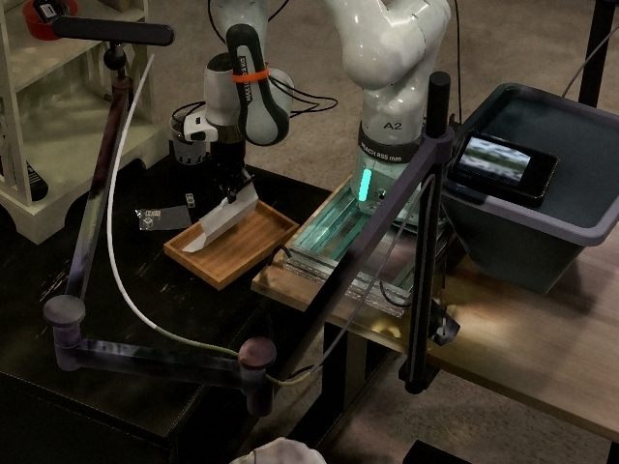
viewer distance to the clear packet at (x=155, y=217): 313 centimeters
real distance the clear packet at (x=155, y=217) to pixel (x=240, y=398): 47 centimeters
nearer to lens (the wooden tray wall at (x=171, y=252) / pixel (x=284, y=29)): The wooden tray wall at (x=171, y=252)
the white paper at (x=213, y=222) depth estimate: 297 centimeters
